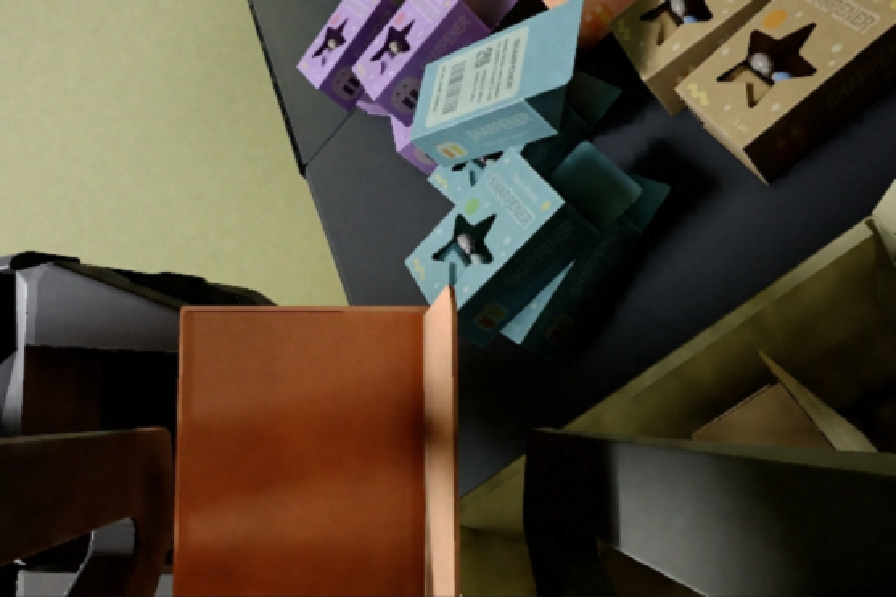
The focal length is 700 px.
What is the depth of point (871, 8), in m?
0.262
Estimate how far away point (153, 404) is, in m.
0.216
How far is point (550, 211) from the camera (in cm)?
29.6
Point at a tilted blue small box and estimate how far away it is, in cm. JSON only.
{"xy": [525, 94], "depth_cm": 33.4}
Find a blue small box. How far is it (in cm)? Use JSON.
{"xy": [491, 285], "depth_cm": 31.1}
